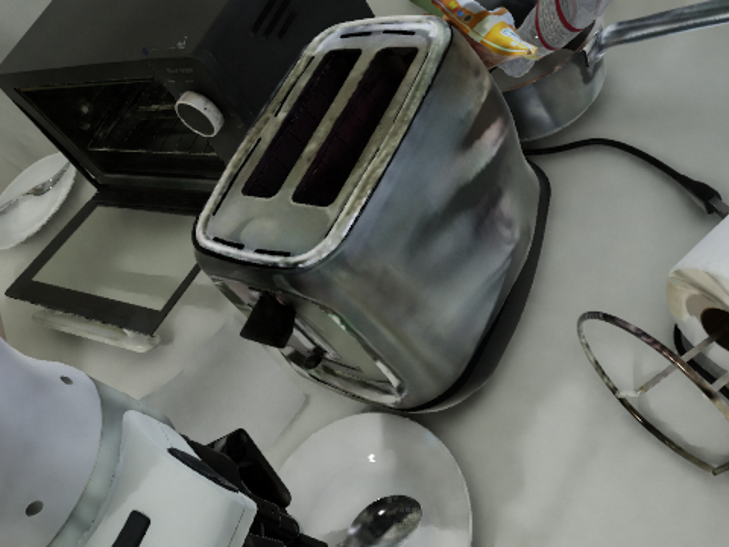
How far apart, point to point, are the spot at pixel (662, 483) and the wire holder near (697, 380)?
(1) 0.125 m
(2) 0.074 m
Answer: 1
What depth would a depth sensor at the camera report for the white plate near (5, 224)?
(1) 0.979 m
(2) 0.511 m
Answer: 1
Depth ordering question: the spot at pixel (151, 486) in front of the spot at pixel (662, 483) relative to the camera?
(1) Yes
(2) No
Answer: 1
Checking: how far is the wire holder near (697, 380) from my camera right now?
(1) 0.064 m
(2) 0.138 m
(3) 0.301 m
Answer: 3
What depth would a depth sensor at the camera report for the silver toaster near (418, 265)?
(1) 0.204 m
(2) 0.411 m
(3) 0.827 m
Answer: 2
